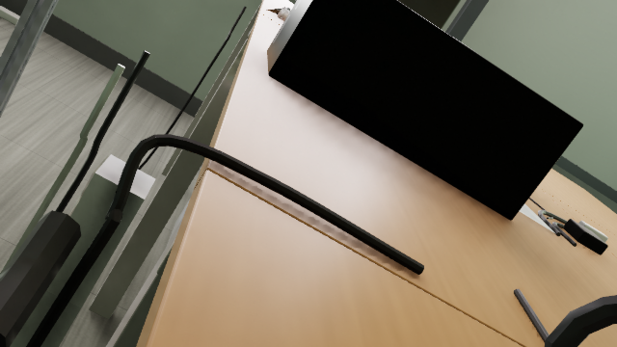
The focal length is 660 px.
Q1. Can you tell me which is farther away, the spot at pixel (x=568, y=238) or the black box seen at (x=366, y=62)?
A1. the spot at pixel (x=568, y=238)

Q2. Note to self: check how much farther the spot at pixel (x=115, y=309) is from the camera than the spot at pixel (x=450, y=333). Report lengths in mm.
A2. 1174 millimetres

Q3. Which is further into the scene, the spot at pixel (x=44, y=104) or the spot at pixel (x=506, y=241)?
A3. the spot at pixel (x=44, y=104)

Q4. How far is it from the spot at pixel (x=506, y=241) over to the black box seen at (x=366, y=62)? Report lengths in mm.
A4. 238 millimetres

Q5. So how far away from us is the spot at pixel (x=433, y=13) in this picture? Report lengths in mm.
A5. 1222 millimetres

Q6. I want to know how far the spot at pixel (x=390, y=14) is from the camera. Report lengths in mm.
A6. 701 millimetres

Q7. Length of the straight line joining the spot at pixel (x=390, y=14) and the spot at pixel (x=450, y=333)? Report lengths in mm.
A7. 435 millimetres

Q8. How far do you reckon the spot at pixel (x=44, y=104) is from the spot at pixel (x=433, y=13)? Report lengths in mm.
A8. 1592 millimetres

